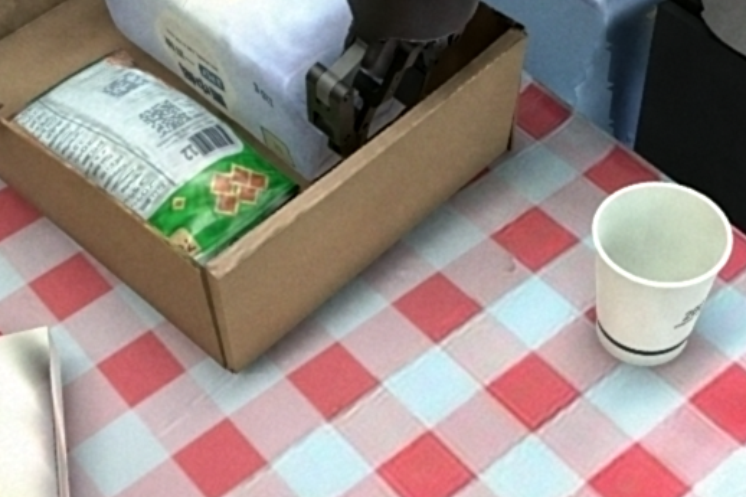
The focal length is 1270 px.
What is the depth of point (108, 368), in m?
0.74
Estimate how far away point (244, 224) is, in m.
0.78
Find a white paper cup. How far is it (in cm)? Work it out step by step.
Pixel: (663, 222)
Edges: (606, 348), (686, 187)
Size in the image = sqrt((686 - 606)^2 + (348 - 187)^2) = 180 px
Real size: about 10.3 cm
Distance = focal length * real size / size in the image = 1270 * 10.3 / 180 = 72.7 cm
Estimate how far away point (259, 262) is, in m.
0.67
